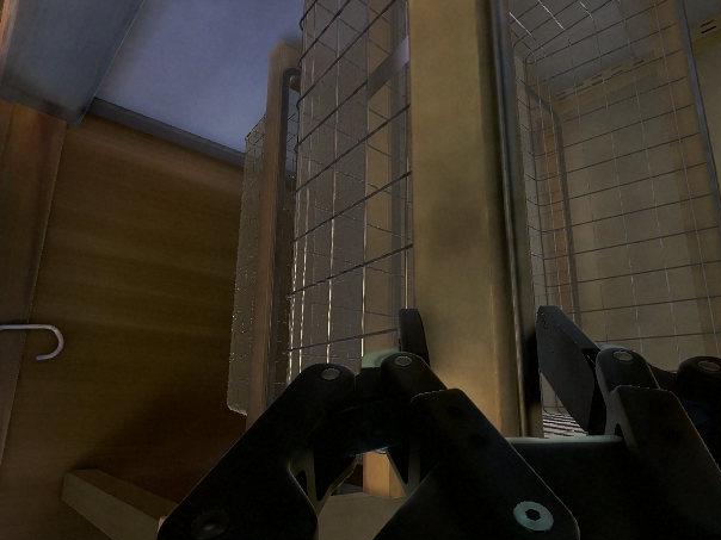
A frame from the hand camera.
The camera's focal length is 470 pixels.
Q1. Find the left/right offset of the spot at pixel (364,196) relative to the tips of the gripper. I need it in inches.
A1. Left 1.6 in.

Q2. Find the left/right offset of the spot at pixel (306,23) relative to the tips of the gripper. I need it in inches.
A2. Left 3.4 in.

Q3. Find the left/right offset of the spot at pixel (433,219) relative to the tips of the gripper. I need it in inches.
A3. Left 0.6 in.

Q4. If we only count the gripper's forward direction, how far is the spot at pixel (433,219) from the fingertips? I need it in inches.
A4. Roughly 0.5 in.

Q5. How far ahead, along the approach direction, is the spot at pixel (364,196) from the gripper fingers? I need it in inches.
A5. Roughly 3.4 in.

